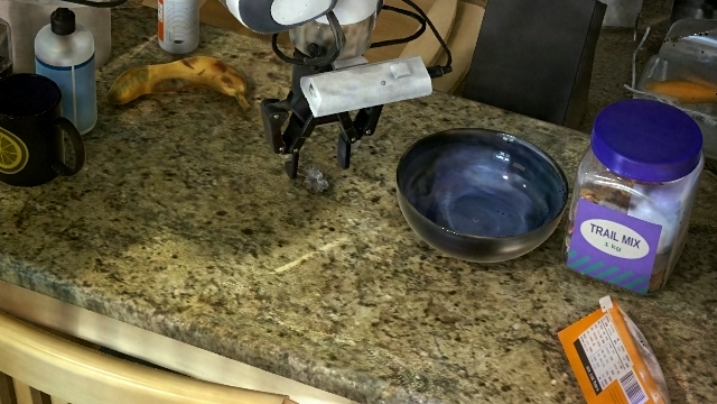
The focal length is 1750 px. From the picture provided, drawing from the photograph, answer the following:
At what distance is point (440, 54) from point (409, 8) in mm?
94

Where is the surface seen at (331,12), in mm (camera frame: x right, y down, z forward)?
(-28, -189, 1754)

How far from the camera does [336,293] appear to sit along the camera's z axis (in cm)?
184.6

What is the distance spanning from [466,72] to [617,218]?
579 mm

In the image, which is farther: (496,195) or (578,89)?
(578,89)

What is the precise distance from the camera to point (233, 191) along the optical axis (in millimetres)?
1963

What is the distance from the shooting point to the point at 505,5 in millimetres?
2150

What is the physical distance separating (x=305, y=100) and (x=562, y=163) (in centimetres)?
34.5

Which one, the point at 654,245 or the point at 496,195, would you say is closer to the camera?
the point at 654,245

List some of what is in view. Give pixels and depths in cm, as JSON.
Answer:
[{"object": "orange packet", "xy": [615, 346], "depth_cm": 176.0}, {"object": "bowl", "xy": [483, 199], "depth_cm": 196.4}, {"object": "clear jar", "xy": [629, 253], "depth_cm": 183.8}, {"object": "black mug", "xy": [44, 125], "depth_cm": 189.9}, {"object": "pill bottle", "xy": [184, 18], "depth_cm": 212.2}]

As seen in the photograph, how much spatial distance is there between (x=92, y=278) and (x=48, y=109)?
19.8cm

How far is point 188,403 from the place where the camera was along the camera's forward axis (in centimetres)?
162.7

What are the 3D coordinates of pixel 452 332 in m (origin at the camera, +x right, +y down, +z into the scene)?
(0.097, 0.135, 1.812)

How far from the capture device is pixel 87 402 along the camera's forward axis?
1675 mm

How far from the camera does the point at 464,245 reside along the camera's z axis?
6.027 feet

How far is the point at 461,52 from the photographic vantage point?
2367 millimetres

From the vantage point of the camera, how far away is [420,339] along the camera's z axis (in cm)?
180.2

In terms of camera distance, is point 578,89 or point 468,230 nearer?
point 468,230
